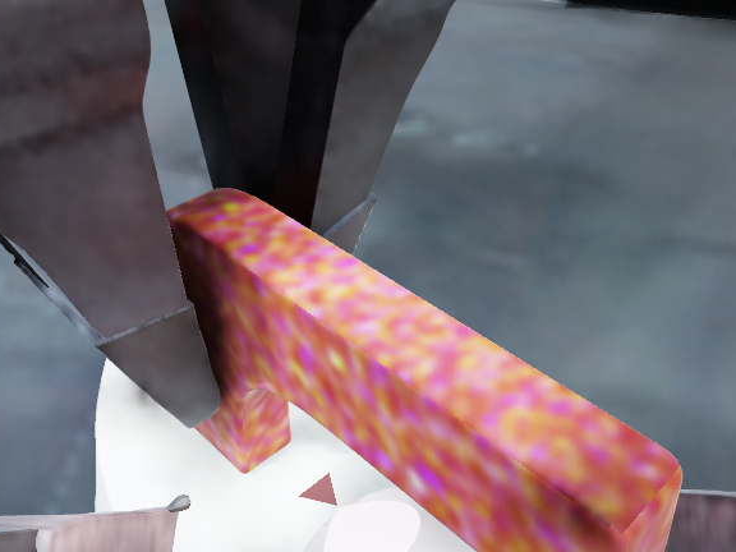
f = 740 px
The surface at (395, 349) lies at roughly 7.1 centimetres from the camera.
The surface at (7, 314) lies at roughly 19.8 centimetres from the camera.
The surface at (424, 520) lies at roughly 10.2 centimetres from the camera.
